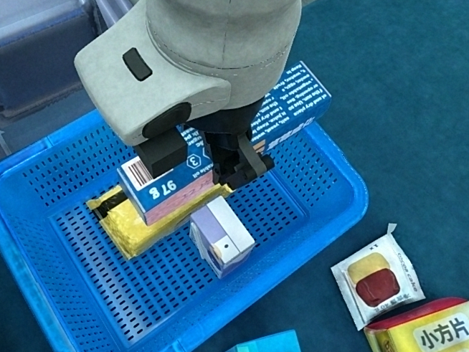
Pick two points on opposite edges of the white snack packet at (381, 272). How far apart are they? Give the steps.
Real span ≈ 9.3 cm
Edges: (341, 291), (409, 260)
Apparent span = √((409 − 341)² + (291 − 260)²) = 75 px
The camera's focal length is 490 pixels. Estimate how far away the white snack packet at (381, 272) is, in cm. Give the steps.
Depth = focal length × real span ÷ apparent span = 490 × 9.3 ÷ 75 = 60.8 cm
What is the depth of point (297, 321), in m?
0.575
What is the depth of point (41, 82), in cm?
80.9
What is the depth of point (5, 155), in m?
1.010
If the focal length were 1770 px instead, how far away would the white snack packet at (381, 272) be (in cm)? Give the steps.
Depth = focal length × real span ÷ apparent span = 1770 × 9.3 ÷ 75 = 219.5 cm
